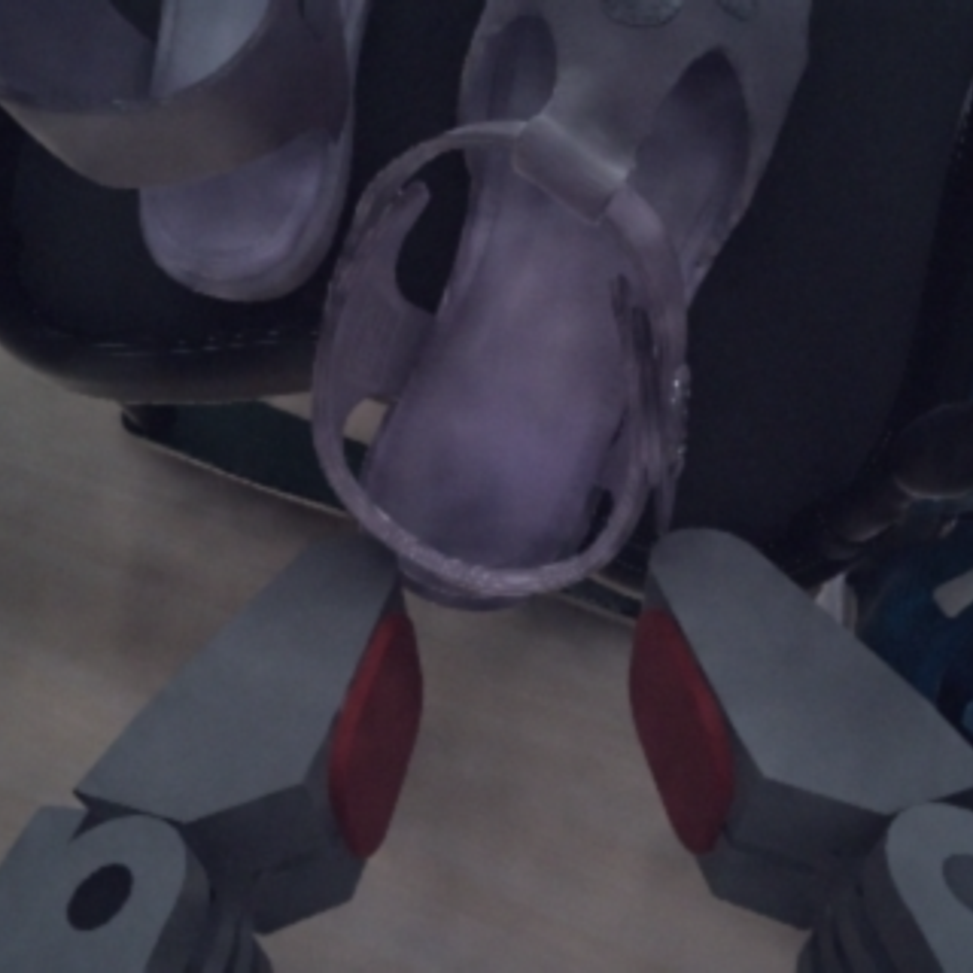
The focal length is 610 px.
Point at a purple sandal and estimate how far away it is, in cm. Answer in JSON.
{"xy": [557, 247], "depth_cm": 13.6}
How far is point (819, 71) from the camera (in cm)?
14.9
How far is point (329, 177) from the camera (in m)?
0.15
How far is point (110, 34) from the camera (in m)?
0.14
